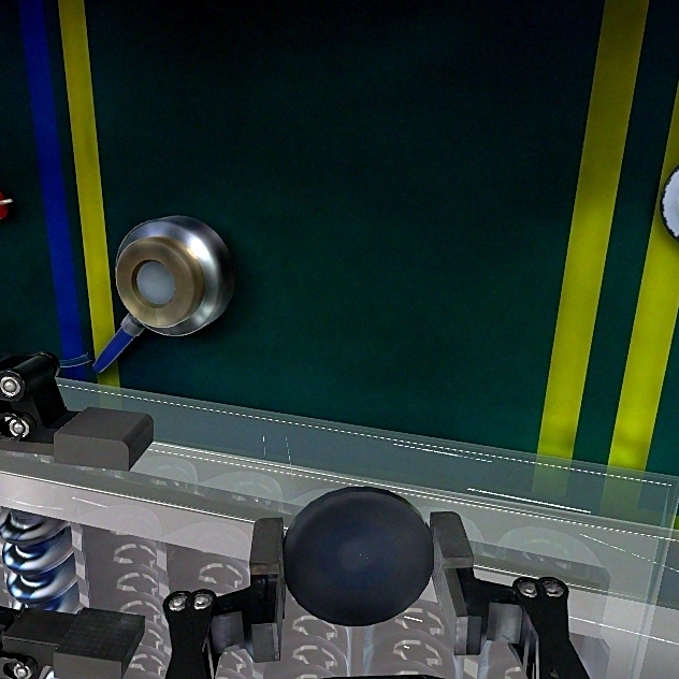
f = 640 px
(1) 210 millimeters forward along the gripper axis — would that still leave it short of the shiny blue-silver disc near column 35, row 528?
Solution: No
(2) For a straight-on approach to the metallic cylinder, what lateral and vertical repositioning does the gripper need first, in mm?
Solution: 74 to the left and 33 up
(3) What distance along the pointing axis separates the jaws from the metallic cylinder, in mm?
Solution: 149
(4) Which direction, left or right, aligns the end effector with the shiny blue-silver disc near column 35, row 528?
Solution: left
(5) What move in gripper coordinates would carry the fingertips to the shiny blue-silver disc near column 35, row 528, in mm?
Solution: 150 to the left, 91 down and 122 forward
